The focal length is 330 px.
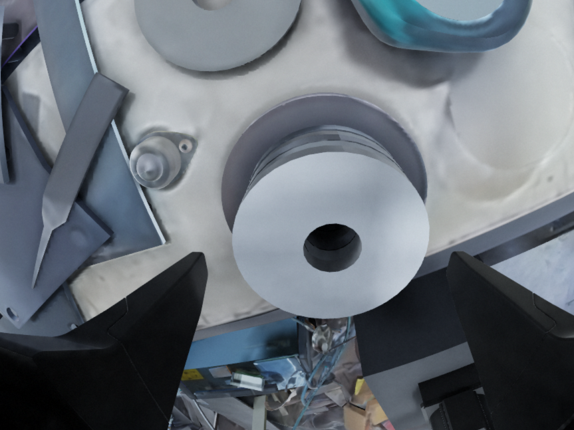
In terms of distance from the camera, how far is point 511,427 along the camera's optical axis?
2.44 inches

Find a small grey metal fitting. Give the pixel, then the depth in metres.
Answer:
(172,149), 0.147 metres

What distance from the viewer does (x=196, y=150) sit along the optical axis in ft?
0.508

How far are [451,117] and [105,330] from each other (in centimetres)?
16.1

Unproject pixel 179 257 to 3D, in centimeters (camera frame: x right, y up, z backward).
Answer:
(-6.4, -2.5, -18.6)

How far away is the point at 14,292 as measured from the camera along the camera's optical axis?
183mm

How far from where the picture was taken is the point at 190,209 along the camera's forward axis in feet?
0.559

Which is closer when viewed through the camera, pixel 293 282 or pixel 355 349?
pixel 293 282

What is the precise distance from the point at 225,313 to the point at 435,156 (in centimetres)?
15.8

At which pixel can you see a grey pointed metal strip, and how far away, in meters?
[90, 108], 0.135 meters

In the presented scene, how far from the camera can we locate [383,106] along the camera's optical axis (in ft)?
0.461

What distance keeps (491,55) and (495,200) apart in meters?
0.081

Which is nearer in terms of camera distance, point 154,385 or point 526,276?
point 154,385

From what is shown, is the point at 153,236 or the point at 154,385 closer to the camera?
the point at 154,385

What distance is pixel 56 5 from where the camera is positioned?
0.114m

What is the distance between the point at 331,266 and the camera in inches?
5.02

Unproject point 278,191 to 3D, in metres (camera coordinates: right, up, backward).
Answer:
(-0.003, 0.008, -0.109)

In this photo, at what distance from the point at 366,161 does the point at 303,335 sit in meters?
1.125

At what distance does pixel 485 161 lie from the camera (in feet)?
0.491
